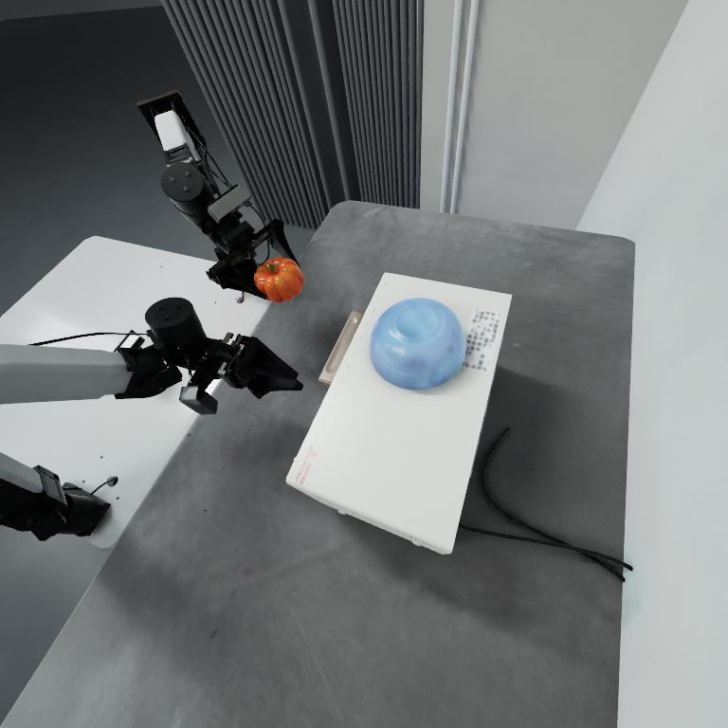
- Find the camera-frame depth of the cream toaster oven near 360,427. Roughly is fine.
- 0.41 m.
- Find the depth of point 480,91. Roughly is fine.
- 1.19 m.
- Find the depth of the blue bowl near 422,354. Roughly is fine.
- 0.39 m.
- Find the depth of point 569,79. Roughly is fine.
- 1.07 m.
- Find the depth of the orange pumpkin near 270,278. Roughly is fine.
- 0.55 m.
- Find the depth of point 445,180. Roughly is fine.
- 1.49 m.
